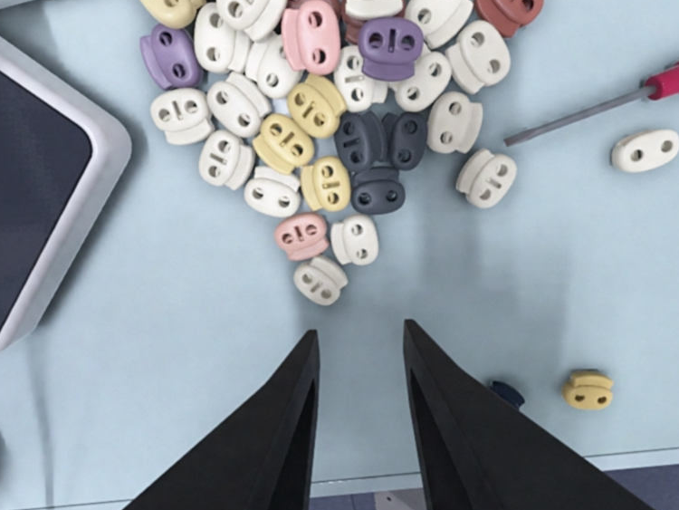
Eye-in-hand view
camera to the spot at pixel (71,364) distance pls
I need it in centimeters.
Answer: 16.1
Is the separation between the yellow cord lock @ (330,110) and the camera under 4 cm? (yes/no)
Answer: No
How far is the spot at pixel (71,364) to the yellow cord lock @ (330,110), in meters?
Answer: 0.159
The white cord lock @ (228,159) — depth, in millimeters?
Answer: 117
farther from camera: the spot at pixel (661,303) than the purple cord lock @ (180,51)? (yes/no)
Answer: Yes
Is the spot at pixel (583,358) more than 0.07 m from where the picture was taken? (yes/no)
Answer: Yes
